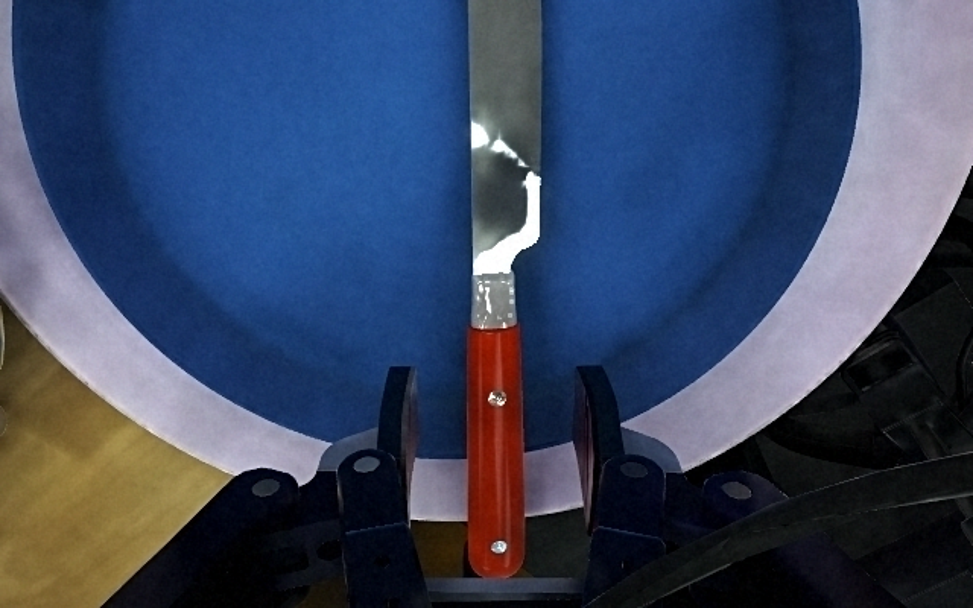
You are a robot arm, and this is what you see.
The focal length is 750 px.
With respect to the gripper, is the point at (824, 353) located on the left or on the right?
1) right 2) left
1
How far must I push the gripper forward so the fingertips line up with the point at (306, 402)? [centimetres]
2.1 cm.
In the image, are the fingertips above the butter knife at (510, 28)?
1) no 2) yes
1
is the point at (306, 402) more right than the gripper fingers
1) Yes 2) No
2
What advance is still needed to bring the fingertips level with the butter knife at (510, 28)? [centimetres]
1.1 cm.
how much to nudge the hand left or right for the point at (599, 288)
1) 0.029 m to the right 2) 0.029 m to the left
1
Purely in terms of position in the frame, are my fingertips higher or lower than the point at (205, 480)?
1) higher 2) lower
1
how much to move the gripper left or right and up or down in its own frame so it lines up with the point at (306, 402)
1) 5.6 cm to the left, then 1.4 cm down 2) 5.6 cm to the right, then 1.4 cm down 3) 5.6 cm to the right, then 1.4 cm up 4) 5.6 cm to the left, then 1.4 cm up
1
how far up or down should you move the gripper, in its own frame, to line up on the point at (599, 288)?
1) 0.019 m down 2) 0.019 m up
2
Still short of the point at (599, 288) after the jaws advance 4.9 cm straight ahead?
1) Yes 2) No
2
